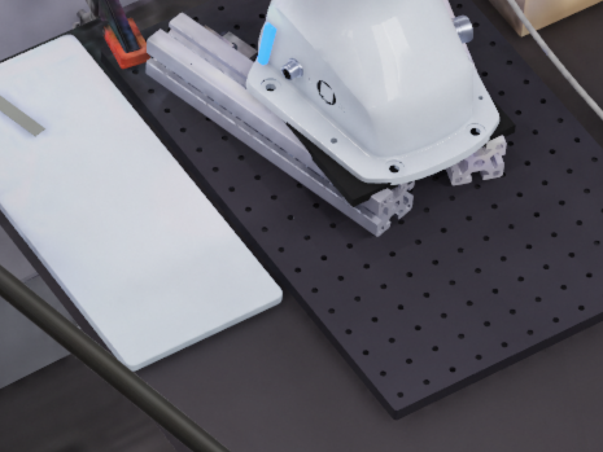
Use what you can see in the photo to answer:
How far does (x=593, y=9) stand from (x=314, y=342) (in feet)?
1.474

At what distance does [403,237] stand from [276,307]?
12.5 centimetres

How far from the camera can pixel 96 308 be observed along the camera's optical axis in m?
4.274

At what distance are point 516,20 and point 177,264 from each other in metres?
0.400

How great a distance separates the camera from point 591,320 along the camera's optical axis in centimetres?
429.1

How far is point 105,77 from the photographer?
4.439m

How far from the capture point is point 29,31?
4.650 meters

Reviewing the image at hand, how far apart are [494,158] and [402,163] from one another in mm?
99

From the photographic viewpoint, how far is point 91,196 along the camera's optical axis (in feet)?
14.278

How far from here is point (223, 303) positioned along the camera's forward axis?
4.283 meters

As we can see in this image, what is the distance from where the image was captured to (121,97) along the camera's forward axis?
4424mm

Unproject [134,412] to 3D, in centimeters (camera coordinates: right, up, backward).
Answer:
(-16.4, -18.3, -513.9)

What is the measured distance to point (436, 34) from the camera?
4301 millimetres

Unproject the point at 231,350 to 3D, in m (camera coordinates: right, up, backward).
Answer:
(-0.057, -0.101, -4.264)
